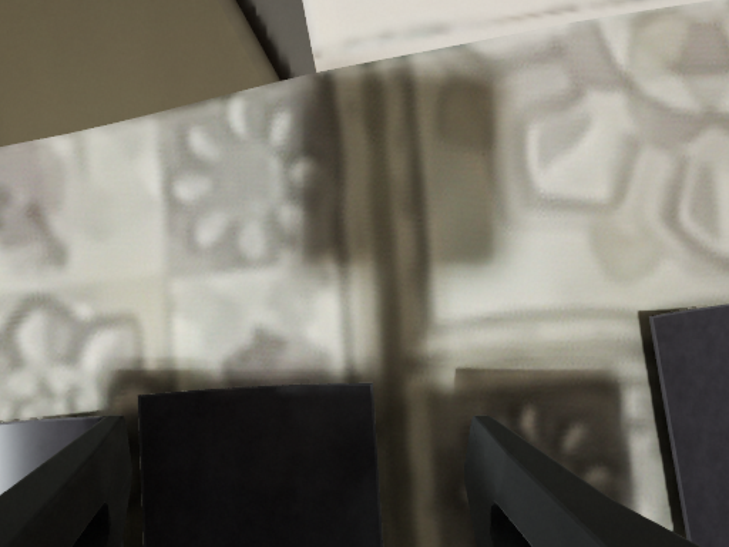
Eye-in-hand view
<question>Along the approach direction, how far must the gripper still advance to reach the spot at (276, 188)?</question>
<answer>4.7 centimetres forward.</answer>
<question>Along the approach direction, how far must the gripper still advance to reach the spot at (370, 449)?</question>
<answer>1.5 centimetres forward.</answer>
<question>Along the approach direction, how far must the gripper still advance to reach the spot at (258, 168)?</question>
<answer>4.9 centimetres forward.</answer>
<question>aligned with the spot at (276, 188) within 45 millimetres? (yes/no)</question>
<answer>Yes.</answer>
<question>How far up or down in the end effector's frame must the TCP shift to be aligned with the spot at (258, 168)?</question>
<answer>Go 3.4 centimetres up.</answer>
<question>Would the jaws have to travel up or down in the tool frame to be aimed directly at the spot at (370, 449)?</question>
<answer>Shift down.</answer>
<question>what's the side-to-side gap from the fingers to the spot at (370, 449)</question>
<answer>1.5 centimetres right, more or less.</answer>
